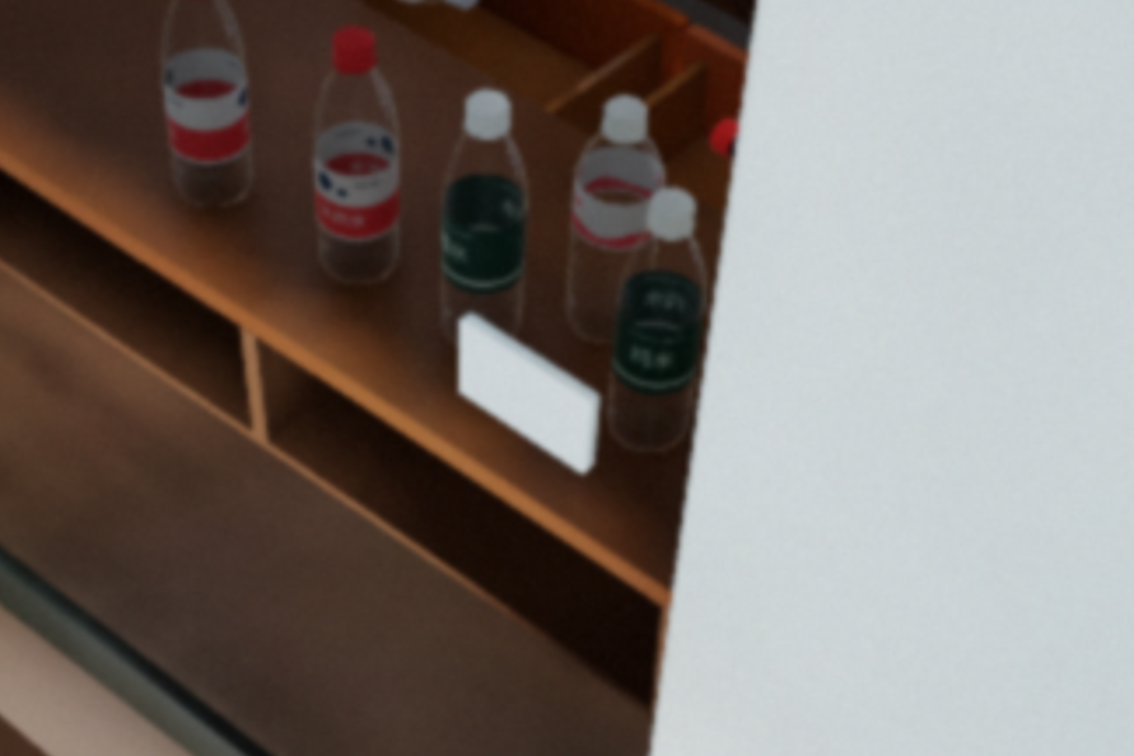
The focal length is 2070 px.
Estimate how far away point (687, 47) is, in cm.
196.9
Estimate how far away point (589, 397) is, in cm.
138.6
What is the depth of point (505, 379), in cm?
143.1
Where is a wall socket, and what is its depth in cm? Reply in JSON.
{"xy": [554, 425], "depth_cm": 142.3}
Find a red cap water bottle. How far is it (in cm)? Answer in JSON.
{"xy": [204, 103], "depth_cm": 160.1}
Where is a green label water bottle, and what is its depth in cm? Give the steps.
Location: (659, 264)
Edge pixels: (612, 337), (699, 346)
Size in the image = √((699 - 612)² + (346 - 337)²) = 87 px
True size ≈ 6.2 cm
Distance = focal length × true size / size in the image = 2070 × 6.2 / 87 = 147.5 cm
